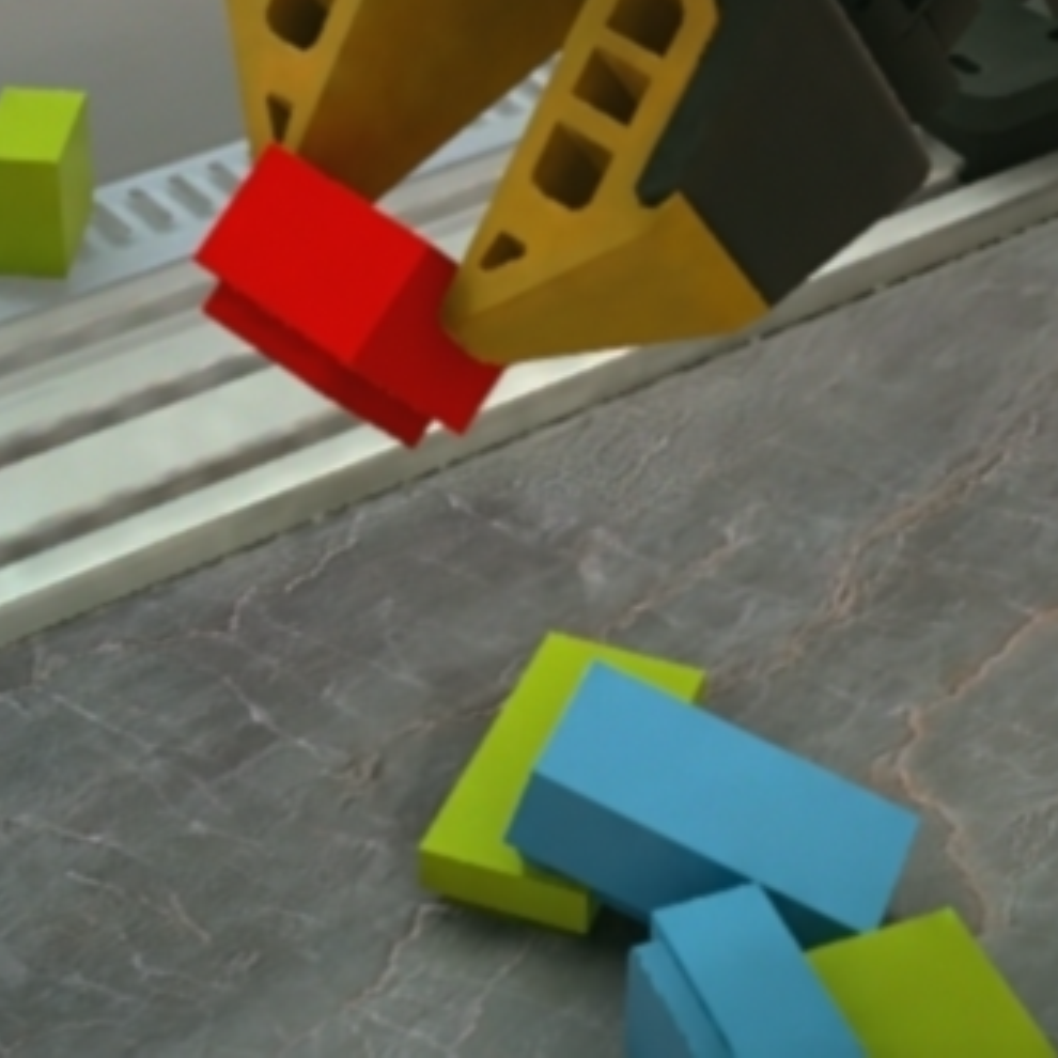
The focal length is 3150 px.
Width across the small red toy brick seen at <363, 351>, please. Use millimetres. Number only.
24
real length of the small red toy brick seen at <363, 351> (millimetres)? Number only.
44
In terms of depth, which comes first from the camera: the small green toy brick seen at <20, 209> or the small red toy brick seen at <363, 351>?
small red toy brick
